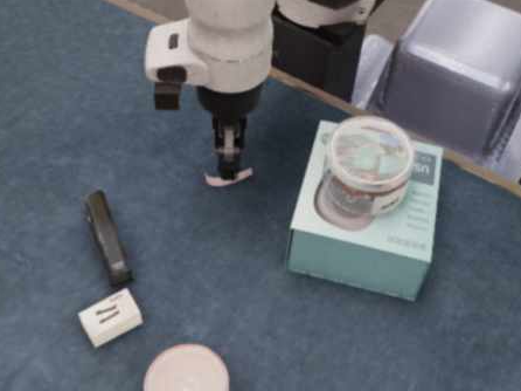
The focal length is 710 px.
the small white box at pixel <102, 315>, width
A) 229 millimeters
B) 61 millimeters
C) 118 millimeters
D) 32 millimeters
-> B
